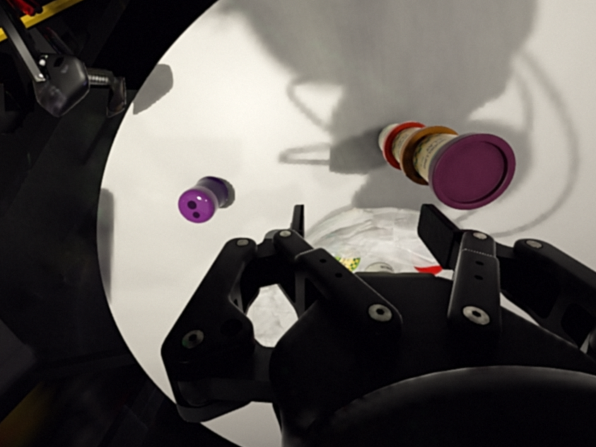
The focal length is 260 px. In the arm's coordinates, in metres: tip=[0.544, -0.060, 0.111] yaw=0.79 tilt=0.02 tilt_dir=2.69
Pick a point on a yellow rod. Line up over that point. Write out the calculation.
Yellow rod: pixel (60, 1)
Where the gripper would land: (336, 155)
Error right in the picture ≈ -0.253 m
Error up in the picture ≈ 0.150 m
Picture right, in the arm's axes = (cos(yaw), sin(yaw)) = (cos(0.79), sin(0.79)) = (0.704, 0.710)
Picture up, in the arm's axes = (-sin(yaw), cos(yaw)) = (-0.710, 0.704)
Move = error right · picture right + error up · picture up = -0.253 · (0.704, 0.710) + 0.150 · (-0.710, 0.704) = (-0.285, -0.074) m
Goal = tip + move = (0.544, -0.060) + (-0.285, -0.074) = (0.259, -0.134) m
Distance to move = √((-0.285)² + (-0.074)²) = 0.294 m
Lined up before the move (within 0.02 m)? 0.294 ≥ 0.02, so no
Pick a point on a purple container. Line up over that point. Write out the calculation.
Purple container: pixel (204, 181)
Where the gripper would land: (336, 155)
Error right in the picture ≈ -0.168 m
Error up in the picture ≈ -0.029 m
Picture right, in the arm's axes = (cos(yaw), sin(yaw)) = (cos(0.79), sin(0.79)) = (0.704, 0.710)
Picture up, in the arm's axes = (-sin(yaw), cos(yaw)) = (-0.710, 0.704)
Move = error right · picture right + error up · picture up = -0.168 · (0.704, 0.710) + (-0.029) · (-0.710, 0.704) = (-0.098, -0.140) m
Goal = tip + move = (0.544, -0.060) + (-0.098, -0.140) = (0.446, -0.200) m
Distance to move = √((-0.098)² + (-0.140)²) = 0.171 m
Lined up before the move (within 0.02 m)? 0.171 ≥ 0.02, so no
